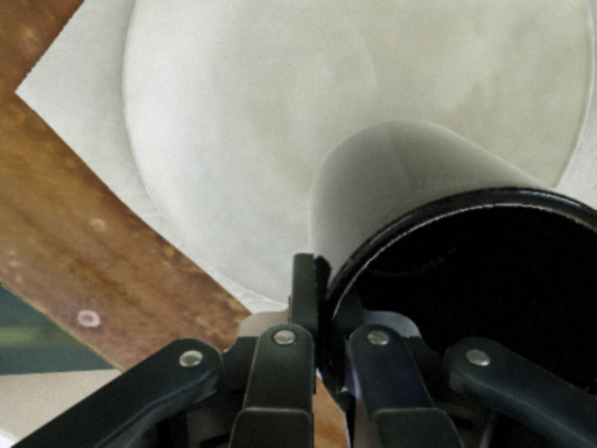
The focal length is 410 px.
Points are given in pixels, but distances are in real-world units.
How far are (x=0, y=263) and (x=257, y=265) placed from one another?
17.4 centimetres

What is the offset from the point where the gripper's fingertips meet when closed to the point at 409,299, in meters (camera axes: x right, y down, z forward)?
(0.043, 0.015, 0.054)

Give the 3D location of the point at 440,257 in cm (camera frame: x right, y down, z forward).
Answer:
(6.7, 1.6, 19.4)

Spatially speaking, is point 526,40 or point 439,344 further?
point 526,40

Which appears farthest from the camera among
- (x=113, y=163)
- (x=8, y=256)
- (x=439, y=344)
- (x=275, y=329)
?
(x=8, y=256)

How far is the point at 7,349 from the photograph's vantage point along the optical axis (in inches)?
51.78

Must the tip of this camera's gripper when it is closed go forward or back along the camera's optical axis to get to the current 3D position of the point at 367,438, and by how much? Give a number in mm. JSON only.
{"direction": "back", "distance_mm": 62}

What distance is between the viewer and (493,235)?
17.0 centimetres

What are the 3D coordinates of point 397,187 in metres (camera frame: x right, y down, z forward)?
(0.025, -0.009, 0.106)

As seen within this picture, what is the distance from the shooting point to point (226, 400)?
7.8 centimetres

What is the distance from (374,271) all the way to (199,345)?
127 millimetres

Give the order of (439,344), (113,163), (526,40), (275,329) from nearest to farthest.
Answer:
(275,329)
(439,344)
(526,40)
(113,163)

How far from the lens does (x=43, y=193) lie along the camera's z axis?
24.9cm

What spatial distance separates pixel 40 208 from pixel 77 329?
93mm

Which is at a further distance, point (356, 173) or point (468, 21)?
point (468, 21)

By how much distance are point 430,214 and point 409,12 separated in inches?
5.88

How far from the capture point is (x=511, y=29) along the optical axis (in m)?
0.19

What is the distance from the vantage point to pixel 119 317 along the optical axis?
28.6cm

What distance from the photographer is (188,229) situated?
0.23 meters

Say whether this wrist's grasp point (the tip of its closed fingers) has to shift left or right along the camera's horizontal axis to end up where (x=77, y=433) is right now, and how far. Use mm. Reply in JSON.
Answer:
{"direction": "left", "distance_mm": 42}

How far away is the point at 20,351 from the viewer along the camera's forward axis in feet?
4.33

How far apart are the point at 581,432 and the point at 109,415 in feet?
0.25

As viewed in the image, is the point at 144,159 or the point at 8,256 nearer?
the point at 144,159

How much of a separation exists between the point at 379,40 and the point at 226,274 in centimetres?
14.7

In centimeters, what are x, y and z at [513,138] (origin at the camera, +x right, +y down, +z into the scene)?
(11.2, -4.5, 21.4)

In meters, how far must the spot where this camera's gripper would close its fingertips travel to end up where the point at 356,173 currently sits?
0.04

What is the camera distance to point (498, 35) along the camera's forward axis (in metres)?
0.20
